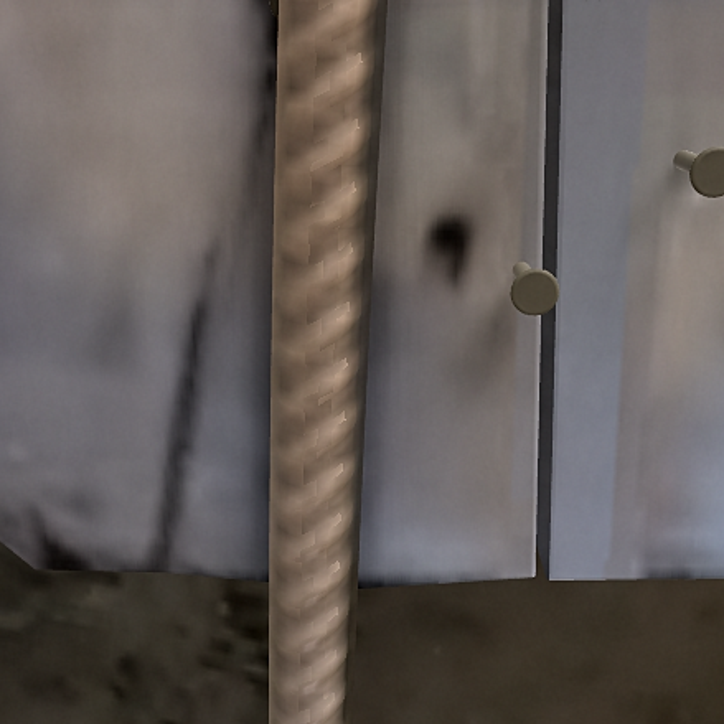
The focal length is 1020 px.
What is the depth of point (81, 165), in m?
0.15
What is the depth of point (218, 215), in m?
0.15
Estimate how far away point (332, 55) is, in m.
0.12
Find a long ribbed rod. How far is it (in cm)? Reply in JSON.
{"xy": [307, 109], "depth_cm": 12.6}
